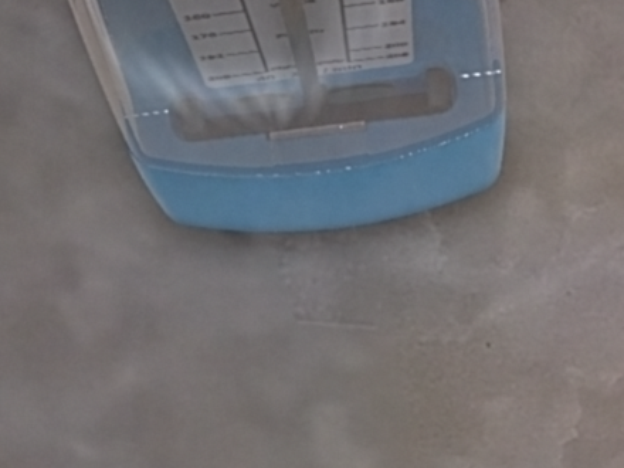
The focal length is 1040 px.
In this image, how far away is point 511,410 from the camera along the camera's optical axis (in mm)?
279

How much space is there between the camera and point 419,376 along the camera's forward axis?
0.922 ft

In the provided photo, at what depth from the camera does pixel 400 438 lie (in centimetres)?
28.1

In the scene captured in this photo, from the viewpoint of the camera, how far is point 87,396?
286mm

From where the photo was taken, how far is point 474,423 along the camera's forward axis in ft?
0.918

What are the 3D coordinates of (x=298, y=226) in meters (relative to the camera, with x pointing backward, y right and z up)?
(-0.274, -0.003, 0.002)

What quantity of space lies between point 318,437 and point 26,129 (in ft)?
0.379

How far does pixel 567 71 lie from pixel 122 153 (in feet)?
0.402

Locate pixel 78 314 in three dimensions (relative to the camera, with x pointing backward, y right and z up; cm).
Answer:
(-28.7, -6.4, -2.2)

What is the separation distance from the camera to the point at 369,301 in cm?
28.3

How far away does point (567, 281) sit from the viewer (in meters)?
0.280

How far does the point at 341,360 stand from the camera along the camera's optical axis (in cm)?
28.2

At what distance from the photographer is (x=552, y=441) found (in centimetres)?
27.8

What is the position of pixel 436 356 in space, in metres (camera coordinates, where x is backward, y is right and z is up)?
(-0.281, 0.034, -0.034)
